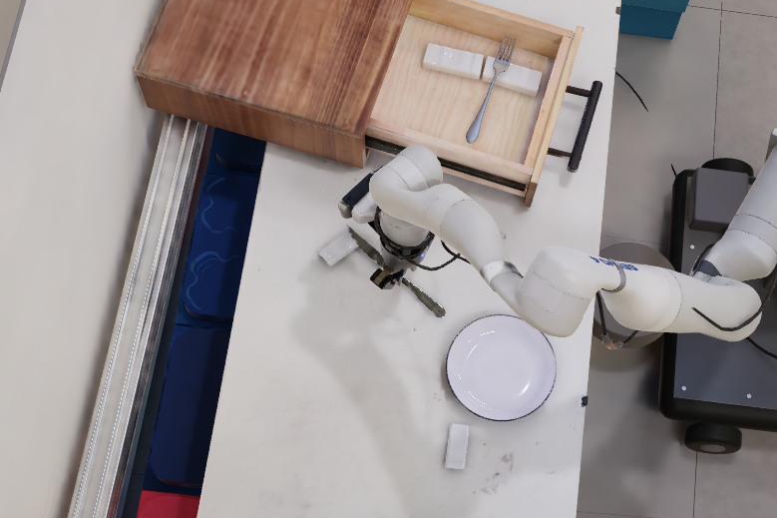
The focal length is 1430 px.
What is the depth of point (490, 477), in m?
2.315
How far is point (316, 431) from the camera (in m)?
2.320
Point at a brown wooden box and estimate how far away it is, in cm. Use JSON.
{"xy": [346, 90], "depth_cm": 239.5}
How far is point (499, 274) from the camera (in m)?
1.881
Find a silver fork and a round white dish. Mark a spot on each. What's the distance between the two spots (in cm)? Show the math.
Silver fork: pixel (474, 136), depth ≈ 250.2 cm
Round white dish: pixel (500, 361), depth ≈ 237.4 cm
Gap across the image ≈ 38.6 cm
Depth gap = 250.2 - 237.4 = 12.8 cm
Distance = sqrt(gap across the image^2 + depth gap^2) = sqrt(38.6^2 + 12.8^2) = 40.7 cm
